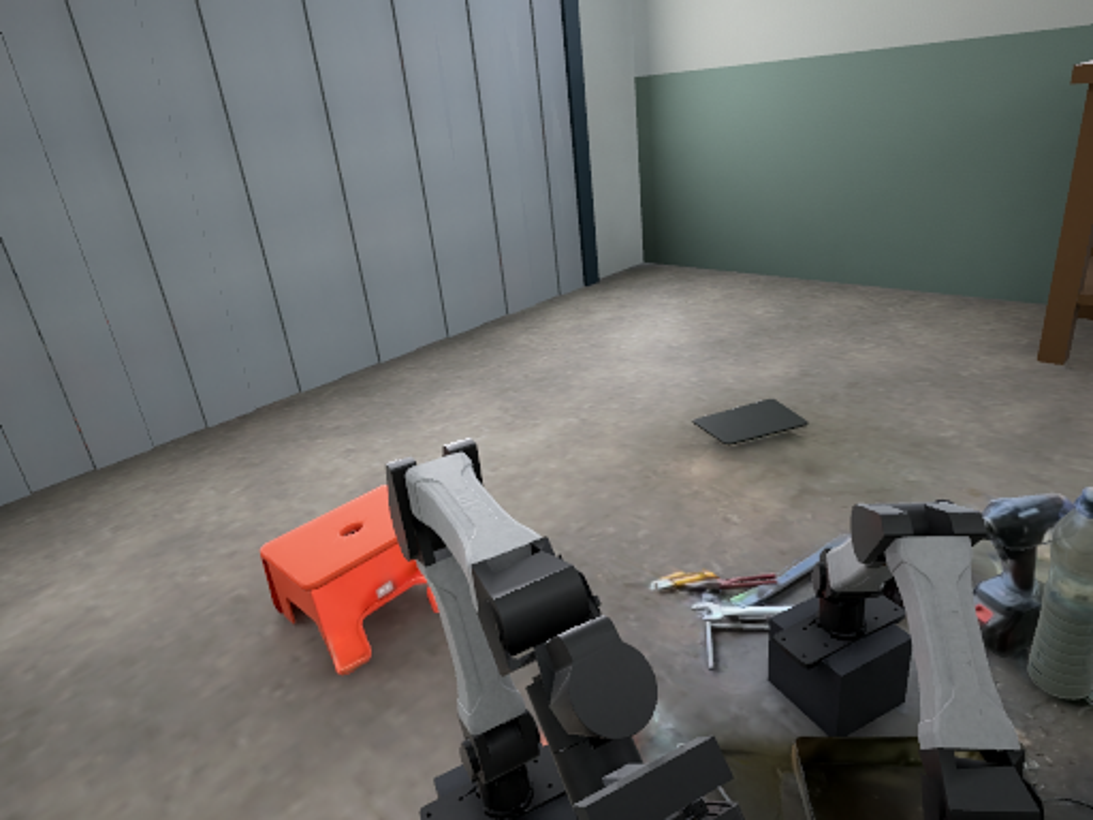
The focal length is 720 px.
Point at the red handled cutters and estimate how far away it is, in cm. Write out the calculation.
Pixel: (711, 586)
Edges: (658, 582), (757, 585)
Size in the image = √((757 - 658)² + (585 - 582)²) = 99 px
Actual size ≈ 18.5 cm
Depth = focal length × actual size / size in the image = 720 × 18.5 / 99 = 134.5 cm
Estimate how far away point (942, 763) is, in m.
0.584
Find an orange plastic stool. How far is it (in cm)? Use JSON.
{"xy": [336, 584], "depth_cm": 123.1}
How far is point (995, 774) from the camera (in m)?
0.576
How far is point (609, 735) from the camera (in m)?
0.423
